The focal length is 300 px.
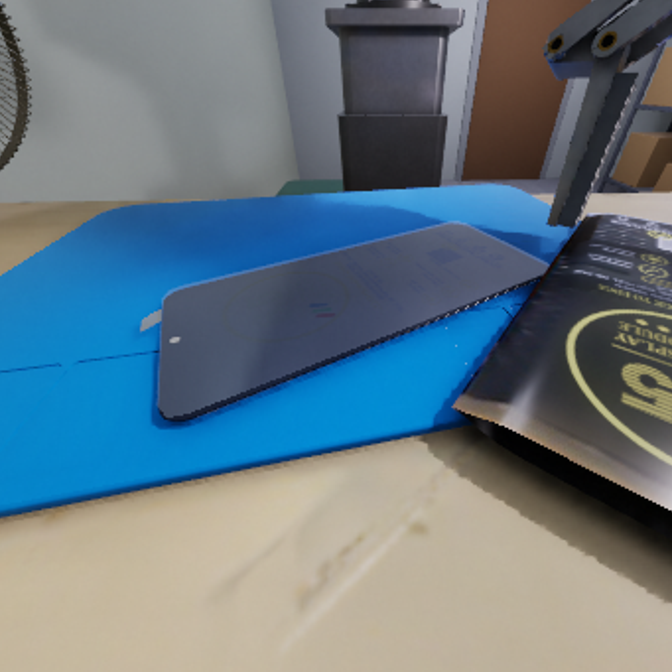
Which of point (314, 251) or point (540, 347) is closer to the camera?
point (540, 347)

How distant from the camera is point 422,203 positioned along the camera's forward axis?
7.44 inches

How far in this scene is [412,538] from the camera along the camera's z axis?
6.3 cm

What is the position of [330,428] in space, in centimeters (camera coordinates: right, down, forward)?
(0.2, 2.1, 7.9)

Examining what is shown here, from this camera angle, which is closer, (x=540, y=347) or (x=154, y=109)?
(x=540, y=347)

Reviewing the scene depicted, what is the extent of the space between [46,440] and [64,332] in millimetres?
47

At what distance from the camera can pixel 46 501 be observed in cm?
7.9

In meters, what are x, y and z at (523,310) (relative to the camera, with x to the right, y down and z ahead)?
(0.068, -0.011, 0.092)

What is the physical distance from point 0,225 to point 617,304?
335 mm

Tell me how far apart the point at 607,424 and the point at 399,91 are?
1.530ft

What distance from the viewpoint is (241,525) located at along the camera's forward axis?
0.071 meters

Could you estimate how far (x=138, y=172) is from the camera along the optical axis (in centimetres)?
107.7

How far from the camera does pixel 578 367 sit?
6.9 cm

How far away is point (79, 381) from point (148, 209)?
15.8 cm

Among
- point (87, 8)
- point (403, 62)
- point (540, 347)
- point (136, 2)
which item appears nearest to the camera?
point (540, 347)

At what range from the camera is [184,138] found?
1274 mm

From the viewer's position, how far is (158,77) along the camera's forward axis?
111.5 cm
